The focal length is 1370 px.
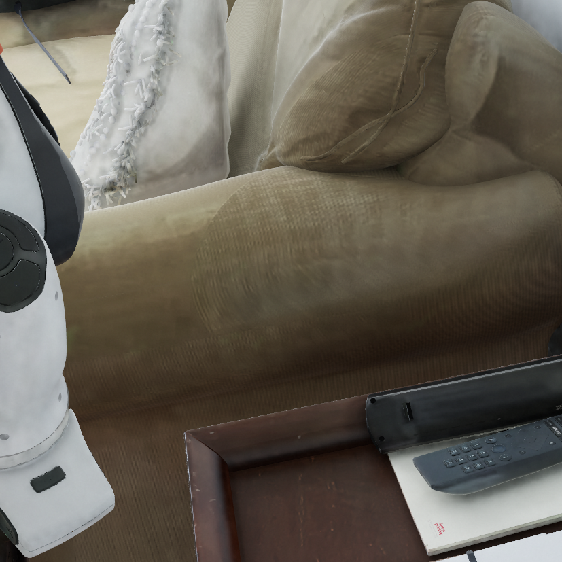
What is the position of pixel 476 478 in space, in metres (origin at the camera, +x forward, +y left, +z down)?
(1.052, -0.150, 0.152)

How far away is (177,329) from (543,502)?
44.8 cm

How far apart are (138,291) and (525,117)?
42.8cm

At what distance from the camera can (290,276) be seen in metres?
1.35

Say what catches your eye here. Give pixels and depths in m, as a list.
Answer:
- black remote control (486, 469): 1.054 m
- black eyeglass case (500, 407): 1.115 m

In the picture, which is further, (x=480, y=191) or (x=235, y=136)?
(x=235, y=136)

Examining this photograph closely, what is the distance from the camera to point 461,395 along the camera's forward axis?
1.12 meters

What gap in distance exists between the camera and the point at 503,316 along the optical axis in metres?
1.42

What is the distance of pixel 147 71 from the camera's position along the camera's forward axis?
58.57 inches

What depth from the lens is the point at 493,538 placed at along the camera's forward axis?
1.04 meters

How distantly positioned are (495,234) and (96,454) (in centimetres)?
49.2

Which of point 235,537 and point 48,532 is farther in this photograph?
point 235,537

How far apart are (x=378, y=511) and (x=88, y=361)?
399mm

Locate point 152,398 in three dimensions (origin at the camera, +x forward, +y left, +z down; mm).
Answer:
(1414, 132, 121)

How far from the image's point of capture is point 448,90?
1361 mm

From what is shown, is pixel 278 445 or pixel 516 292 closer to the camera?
pixel 278 445

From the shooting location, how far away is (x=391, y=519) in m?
1.07

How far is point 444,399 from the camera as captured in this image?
111.9 cm
